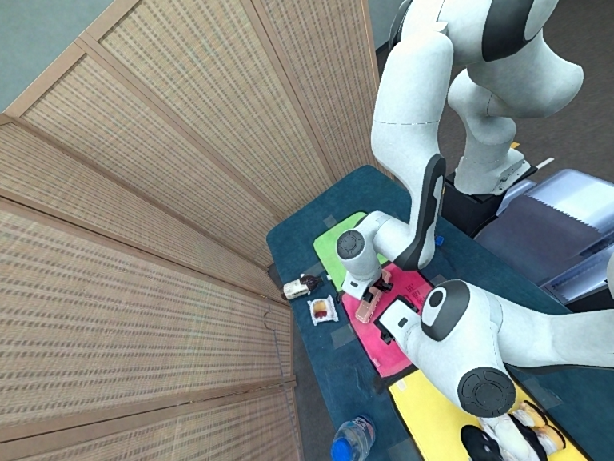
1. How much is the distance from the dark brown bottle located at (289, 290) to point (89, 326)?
611 millimetres.
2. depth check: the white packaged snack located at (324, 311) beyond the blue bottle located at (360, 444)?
Yes.
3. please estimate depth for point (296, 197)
1498 millimetres.
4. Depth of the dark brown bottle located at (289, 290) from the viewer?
812 millimetres.
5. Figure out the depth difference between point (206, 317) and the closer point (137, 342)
257 millimetres.
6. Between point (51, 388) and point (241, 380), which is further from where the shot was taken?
Point (241, 380).
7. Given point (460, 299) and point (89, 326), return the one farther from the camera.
Point (89, 326).
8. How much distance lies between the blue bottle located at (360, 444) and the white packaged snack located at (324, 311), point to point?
354 millimetres.
